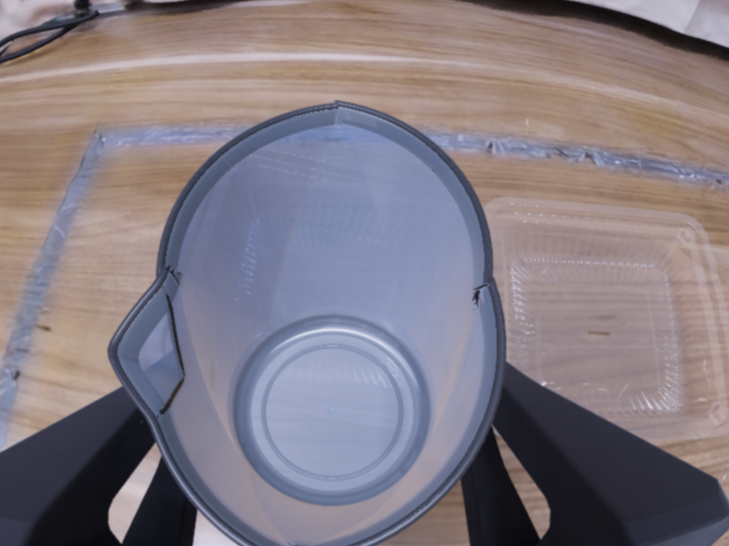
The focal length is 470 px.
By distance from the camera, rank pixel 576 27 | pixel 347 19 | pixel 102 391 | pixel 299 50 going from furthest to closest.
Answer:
pixel 576 27, pixel 347 19, pixel 299 50, pixel 102 391

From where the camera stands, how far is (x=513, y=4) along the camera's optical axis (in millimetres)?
443

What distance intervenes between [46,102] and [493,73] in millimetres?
403

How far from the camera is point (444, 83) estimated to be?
14.25 inches

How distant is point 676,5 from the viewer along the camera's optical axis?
38.3cm

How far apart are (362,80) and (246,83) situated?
0.306ft

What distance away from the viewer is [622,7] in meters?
0.408

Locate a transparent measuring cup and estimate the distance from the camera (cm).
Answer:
(272,377), 15.9 cm

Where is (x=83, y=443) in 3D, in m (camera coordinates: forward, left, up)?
(0.057, 0.041, -0.025)

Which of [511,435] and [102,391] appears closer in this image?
[511,435]

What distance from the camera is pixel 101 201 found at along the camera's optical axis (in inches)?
11.43

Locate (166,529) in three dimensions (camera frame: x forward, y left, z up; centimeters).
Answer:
(8.5, 4.1, -5.6)

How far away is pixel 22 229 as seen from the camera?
27.7cm

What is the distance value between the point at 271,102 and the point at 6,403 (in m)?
0.283

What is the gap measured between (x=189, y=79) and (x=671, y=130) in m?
0.431

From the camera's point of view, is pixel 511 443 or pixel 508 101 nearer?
pixel 511 443

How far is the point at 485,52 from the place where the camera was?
389mm

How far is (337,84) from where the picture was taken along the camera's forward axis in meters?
0.355
